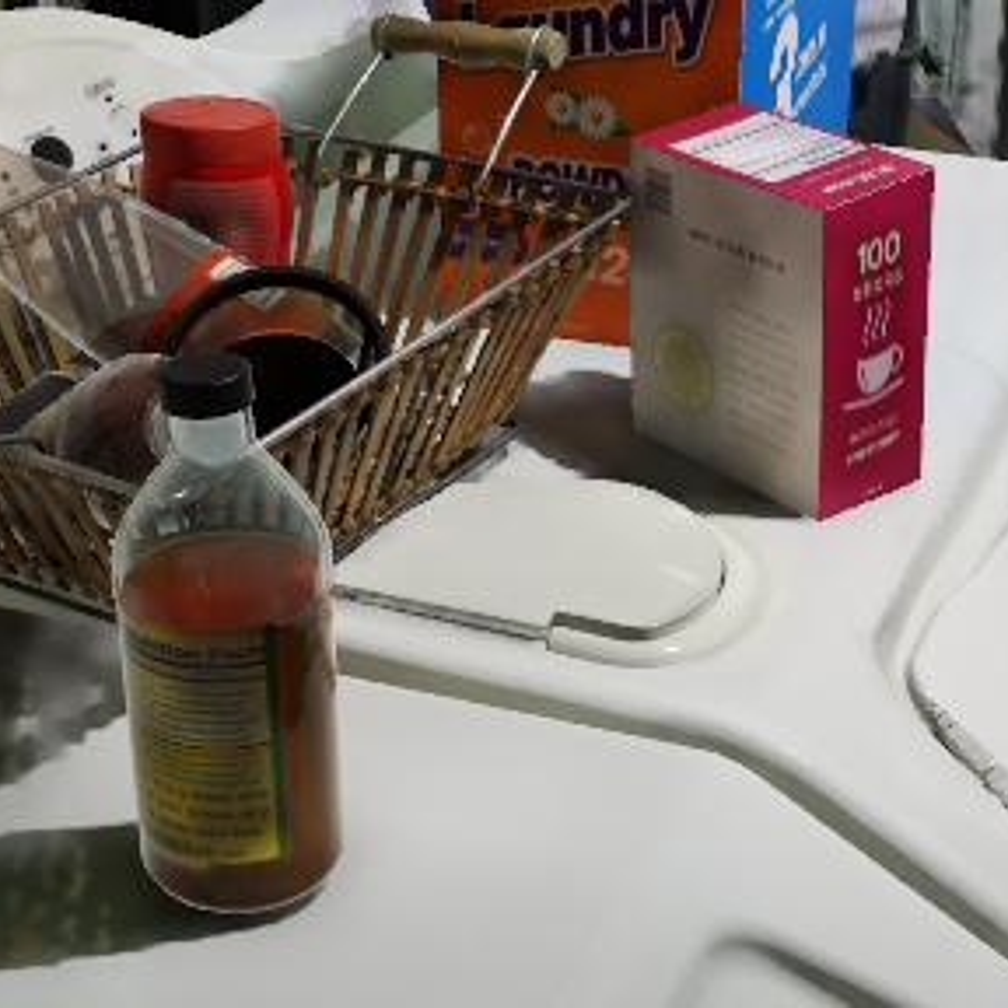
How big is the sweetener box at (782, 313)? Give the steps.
Actual size ≈ 17.2 cm
Edge pixels: (782, 116), (782, 503)
Apparent size = 503 - 116 = 387 px
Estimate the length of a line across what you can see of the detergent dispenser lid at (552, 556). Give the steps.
Actual size ≈ 14.8 cm
Edge pixels: (364, 542), (720, 569)
Apparent size = √((720 - 364)² + (569 - 542)²) = 357 px
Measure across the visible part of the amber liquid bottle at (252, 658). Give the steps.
Actual size ≈ 6.9 cm
Edge pixels: (122, 665), (335, 655)
Apparent size = √((335 - 122)² + (665 - 655)²) = 213 px
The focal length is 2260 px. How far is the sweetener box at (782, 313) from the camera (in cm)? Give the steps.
Depth = focal length · actual size / apparent size = 2260 · 17.2 / 387 = 100.4 cm
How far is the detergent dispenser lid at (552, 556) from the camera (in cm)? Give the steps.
Depth = focal length · actual size / apparent size = 2260 · 14.8 / 357 = 93.7 cm
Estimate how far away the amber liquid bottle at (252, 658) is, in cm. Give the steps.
Depth = focal length · actual size / apparent size = 2260 · 6.9 / 213 = 73.2 cm
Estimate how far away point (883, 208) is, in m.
0.94
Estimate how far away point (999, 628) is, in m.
0.95
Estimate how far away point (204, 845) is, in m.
0.74
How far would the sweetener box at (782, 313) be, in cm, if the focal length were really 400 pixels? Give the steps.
Depth = focal length · actual size / apparent size = 400 · 17.2 / 387 = 17.8 cm
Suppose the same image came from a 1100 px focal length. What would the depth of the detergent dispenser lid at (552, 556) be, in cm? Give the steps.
Depth = focal length · actual size / apparent size = 1100 · 14.8 / 357 = 45.6 cm
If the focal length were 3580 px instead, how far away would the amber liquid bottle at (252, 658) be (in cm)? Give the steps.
Depth = focal length · actual size / apparent size = 3580 · 6.9 / 213 = 116.0 cm
